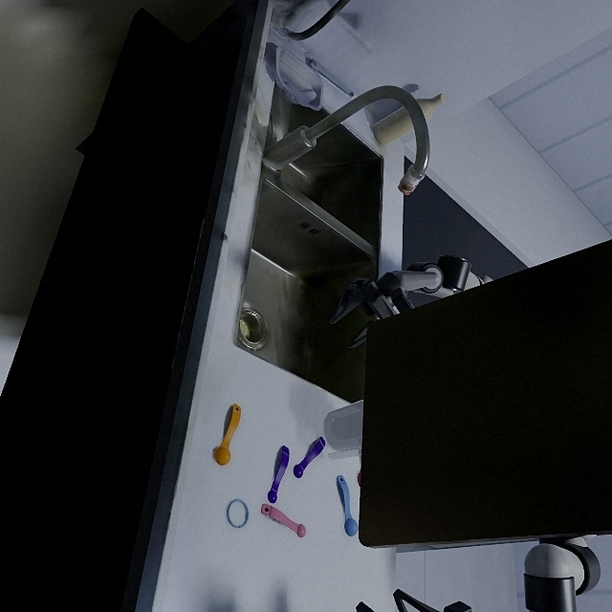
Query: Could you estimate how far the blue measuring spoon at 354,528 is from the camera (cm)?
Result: 122.2
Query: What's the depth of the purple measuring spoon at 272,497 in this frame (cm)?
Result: 111.4
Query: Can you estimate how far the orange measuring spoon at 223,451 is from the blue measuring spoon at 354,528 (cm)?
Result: 32.4
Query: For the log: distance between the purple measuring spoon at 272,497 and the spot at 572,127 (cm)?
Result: 206.9
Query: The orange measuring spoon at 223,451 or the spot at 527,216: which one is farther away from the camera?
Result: spot at 527,216
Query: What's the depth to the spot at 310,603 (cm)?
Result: 111.1
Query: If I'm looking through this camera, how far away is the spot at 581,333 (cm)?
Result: 63.2
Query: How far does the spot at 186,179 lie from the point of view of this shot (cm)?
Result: 208.3
